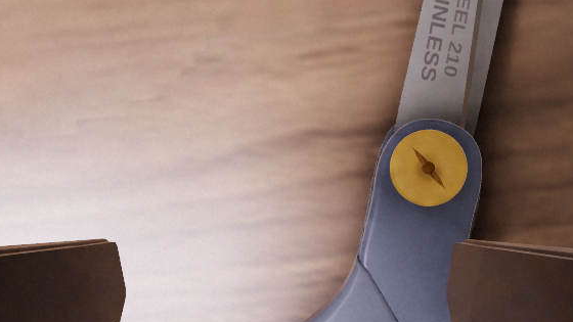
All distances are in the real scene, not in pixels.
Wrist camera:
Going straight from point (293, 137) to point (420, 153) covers 3 cm.
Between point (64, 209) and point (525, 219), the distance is 11 cm.
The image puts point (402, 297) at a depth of 17 cm.
